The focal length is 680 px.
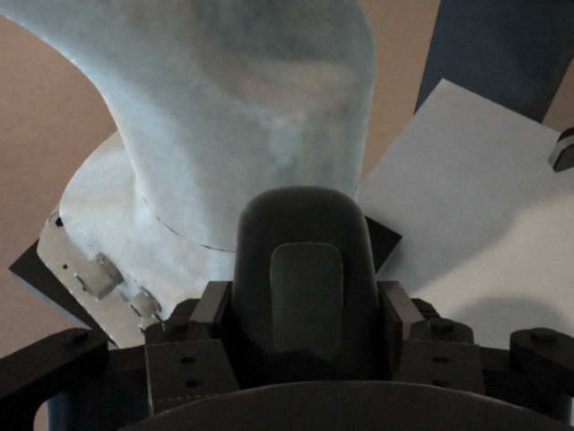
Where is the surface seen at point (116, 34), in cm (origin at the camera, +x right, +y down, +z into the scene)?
(-4.7, -4.9, 18.7)

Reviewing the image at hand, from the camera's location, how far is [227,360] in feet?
0.34

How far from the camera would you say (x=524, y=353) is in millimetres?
125

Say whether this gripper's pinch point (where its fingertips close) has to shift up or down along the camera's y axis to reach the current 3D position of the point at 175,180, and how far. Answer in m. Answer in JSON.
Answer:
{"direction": "up", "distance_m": 0.042}

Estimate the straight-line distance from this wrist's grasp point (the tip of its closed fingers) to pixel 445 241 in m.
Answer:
0.33

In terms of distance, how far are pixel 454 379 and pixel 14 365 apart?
0.07 metres

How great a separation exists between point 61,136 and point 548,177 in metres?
1.22

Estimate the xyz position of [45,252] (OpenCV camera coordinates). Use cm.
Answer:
(-16.1, 2.5, 45.6)

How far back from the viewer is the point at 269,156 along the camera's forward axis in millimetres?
248

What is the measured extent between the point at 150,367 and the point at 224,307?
0.05m

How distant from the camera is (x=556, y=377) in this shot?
117mm

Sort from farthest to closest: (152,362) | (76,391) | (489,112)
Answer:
(489,112), (76,391), (152,362)

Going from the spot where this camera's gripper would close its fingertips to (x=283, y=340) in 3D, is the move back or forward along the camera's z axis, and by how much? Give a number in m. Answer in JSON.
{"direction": "back", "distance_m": 0.034}

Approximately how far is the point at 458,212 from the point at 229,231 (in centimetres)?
25.7

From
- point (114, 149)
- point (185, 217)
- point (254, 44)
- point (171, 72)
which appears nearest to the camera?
point (171, 72)

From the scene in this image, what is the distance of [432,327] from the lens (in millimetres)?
133

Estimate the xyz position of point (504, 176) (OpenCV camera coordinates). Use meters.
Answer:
(0.164, -0.029, 0.516)

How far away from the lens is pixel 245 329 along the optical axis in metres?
0.15

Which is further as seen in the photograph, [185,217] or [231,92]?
[185,217]

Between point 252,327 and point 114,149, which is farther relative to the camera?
point 114,149

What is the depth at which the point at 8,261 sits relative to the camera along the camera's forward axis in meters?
1.33

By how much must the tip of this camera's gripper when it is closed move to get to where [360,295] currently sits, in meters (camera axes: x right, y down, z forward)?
(0.012, -0.010, -0.024)

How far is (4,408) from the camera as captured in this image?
10.4 centimetres

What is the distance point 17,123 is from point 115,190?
126.9 centimetres

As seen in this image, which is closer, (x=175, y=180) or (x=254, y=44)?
(x=254, y=44)

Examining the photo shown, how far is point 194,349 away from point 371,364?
1.88 inches

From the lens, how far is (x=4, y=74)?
5.264 ft
